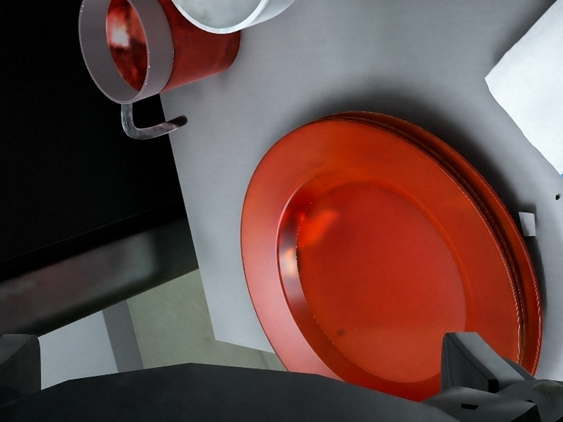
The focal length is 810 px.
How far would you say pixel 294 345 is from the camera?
26.83 inches

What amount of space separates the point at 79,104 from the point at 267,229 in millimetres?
233

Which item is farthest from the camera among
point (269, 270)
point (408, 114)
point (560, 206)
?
point (269, 270)

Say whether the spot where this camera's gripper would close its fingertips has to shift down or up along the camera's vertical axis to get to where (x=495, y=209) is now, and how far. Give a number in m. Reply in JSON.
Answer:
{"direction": "up", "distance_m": 0.035}

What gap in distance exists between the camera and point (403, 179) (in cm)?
54.9

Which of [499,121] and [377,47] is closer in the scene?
[499,121]

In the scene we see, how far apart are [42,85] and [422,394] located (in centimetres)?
42.8

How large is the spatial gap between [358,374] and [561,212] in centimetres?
22.3

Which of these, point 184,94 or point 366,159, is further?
point 184,94

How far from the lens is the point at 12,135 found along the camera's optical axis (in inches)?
28.03

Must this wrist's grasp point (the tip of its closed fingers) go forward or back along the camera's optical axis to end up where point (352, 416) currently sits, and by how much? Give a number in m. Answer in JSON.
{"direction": "back", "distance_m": 0.140}

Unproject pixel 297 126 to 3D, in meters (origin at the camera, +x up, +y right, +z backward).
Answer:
(0.068, 0.013, -0.645)

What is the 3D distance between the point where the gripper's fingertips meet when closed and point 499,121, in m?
0.374

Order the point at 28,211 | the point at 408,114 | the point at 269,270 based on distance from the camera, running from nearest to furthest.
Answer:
the point at 408,114 → the point at 269,270 → the point at 28,211

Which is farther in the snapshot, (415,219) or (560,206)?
(415,219)

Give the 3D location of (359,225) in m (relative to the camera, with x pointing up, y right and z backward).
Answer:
(-0.011, 0.058, -0.605)

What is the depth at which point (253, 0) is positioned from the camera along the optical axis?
605mm

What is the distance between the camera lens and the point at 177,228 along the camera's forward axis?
839 millimetres

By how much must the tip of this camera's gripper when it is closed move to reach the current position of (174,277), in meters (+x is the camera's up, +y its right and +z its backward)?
(-0.036, -0.104, -0.663)

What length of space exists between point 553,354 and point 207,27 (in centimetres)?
32.7

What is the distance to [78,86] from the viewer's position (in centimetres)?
75.6

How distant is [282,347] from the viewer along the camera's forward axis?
0.689 meters

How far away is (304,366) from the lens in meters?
0.679

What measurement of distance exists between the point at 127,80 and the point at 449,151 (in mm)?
281

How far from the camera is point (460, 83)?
0.529 meters

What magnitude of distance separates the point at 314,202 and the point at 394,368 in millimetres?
141

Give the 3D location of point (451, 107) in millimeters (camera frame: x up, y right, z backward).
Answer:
(69, 112, -540)
